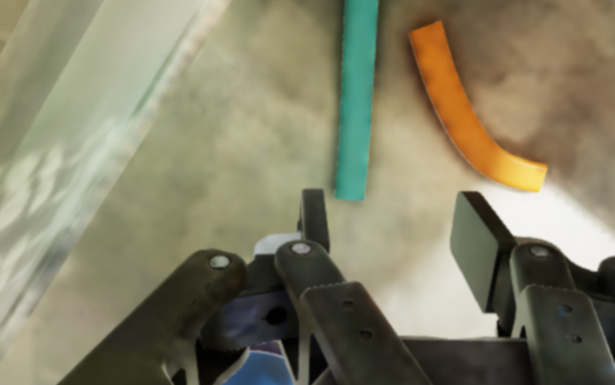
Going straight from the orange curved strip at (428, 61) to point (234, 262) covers 17.5 cm.
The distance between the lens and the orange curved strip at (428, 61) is 25.2 cm.
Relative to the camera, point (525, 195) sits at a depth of 27.9 cm.
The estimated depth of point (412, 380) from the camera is 7.6 cm.
